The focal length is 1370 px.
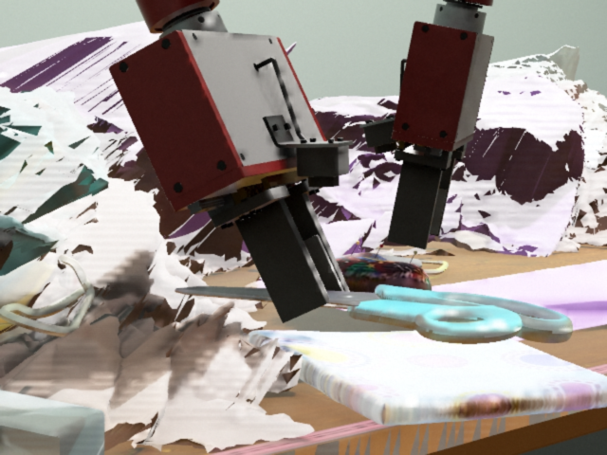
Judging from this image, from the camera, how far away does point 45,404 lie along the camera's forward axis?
505 millimetres

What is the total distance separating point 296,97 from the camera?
811 mm

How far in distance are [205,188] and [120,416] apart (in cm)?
12.6

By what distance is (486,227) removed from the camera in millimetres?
1299

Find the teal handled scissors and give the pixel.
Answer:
(453, 317)

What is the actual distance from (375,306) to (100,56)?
422 millimetres

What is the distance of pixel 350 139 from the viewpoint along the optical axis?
1.43 m

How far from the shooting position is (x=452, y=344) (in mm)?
784

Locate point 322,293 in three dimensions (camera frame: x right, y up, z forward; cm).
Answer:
(1.0, -3.6, 73.7)

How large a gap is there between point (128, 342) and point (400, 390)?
154mm

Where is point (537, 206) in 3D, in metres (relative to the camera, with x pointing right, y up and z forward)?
(0.232, 0.021, 1.357)

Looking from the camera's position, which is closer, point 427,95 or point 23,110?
point 23,110

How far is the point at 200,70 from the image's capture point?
2.282 ft

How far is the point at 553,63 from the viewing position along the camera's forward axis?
5.445 ft

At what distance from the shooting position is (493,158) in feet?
4.40

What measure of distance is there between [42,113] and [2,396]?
0.37 meters

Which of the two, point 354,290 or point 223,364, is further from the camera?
point 354,290

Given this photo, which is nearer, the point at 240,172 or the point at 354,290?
the point at 240,172
